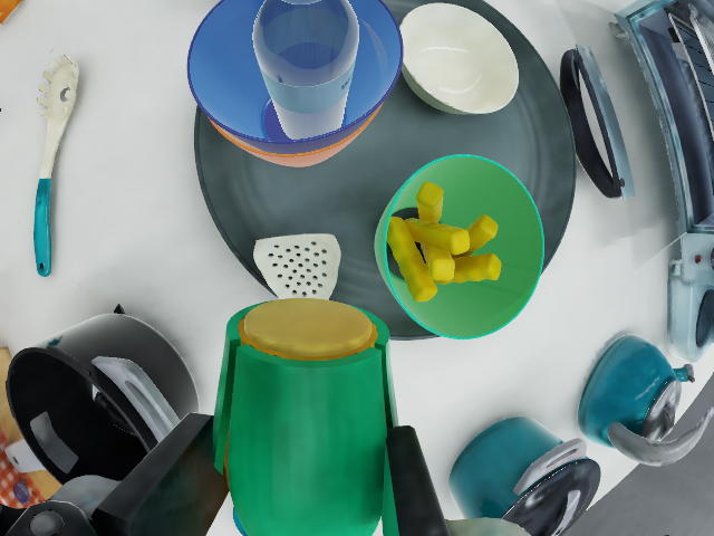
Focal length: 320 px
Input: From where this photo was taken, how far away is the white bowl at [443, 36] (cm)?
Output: 18.0
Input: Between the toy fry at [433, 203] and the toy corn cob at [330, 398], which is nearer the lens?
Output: toy corn cob
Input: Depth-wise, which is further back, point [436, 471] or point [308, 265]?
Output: point [436, 471]
